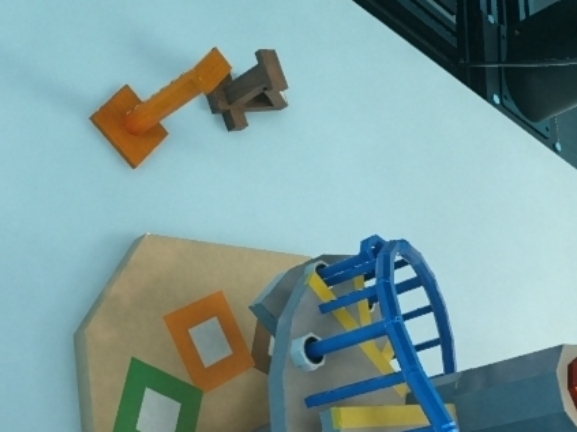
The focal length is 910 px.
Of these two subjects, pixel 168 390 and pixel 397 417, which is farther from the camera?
pixel 168 390

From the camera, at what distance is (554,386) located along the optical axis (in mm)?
345

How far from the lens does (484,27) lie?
0.872m

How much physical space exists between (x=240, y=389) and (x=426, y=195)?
0.899 feet

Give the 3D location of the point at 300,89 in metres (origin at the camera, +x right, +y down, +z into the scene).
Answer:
(0.009, -0.087, 0.633)

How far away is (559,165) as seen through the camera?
2.897 ft

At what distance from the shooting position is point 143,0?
55.5 centimetres

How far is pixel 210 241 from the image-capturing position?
1.723 feet

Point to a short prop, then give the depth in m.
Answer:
[253, 94], 0.558 m

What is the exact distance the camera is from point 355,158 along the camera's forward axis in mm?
651

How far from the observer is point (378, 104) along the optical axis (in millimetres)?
695

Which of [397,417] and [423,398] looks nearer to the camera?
[423,398]

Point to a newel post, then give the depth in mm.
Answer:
(527, 394), 353 mm

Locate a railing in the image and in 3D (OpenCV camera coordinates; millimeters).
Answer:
(315, 349), at (11, 53, 357)

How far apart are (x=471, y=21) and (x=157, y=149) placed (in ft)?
1.602

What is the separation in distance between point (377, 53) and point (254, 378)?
1.055 feet

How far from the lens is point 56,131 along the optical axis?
477mm

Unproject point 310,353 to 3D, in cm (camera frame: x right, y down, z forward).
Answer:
(0.9, 5.5, 35.9)

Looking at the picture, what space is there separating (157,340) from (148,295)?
24 mm
